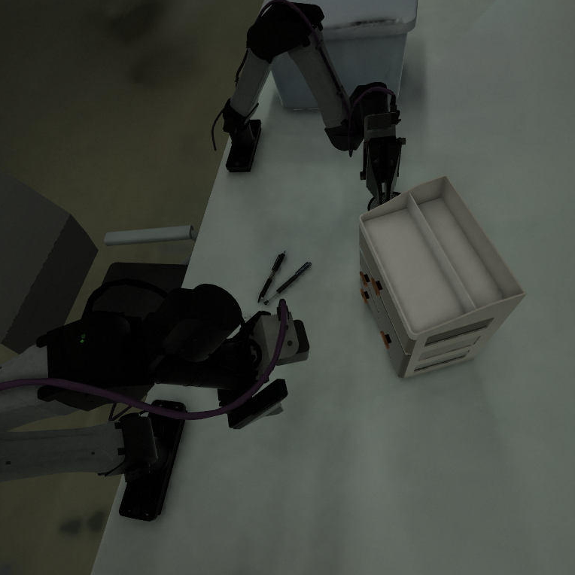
Q: Now determine: the spot at pixel (481, 271) or the spot at pixel (7, 399), which is farther from the camera?
A: The spot at pixel (481, 271)
Q: Tell me the distance between the camera and the spot at pixel (293, 6).
A: About 666 mm
Q: Range to the spot at pixel (376, 89)?
A: About 673 mm
Q: From where this photo was taken, how far away is the spot at pixel (450, 188)?
A: About 584 mm
